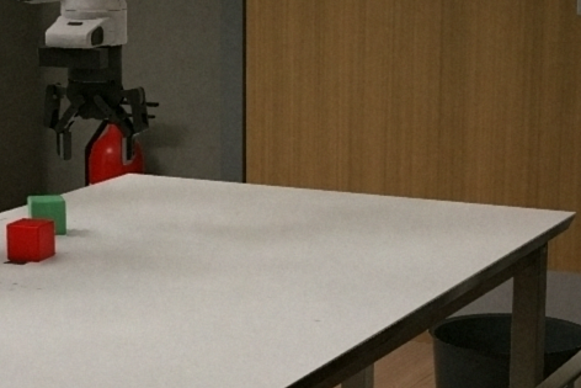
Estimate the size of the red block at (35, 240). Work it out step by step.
True span: about 6.4 cm
Opposite edges: (6, 240), (55, 240)
Apparent span = 55 - 6 = 49 px
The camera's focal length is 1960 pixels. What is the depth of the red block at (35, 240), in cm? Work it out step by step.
Distance from the camera = focal length * true span / apparent span = 1960 * 6.4 / 49 = 256.0 cm
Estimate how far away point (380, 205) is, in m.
2.896
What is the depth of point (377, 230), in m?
2.706
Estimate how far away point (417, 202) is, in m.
2.916
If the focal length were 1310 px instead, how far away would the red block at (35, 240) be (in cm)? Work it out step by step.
Distance from the camera = focal length * true span / apparent span = 1310 * 6.4 / 49 = 171.1 cm
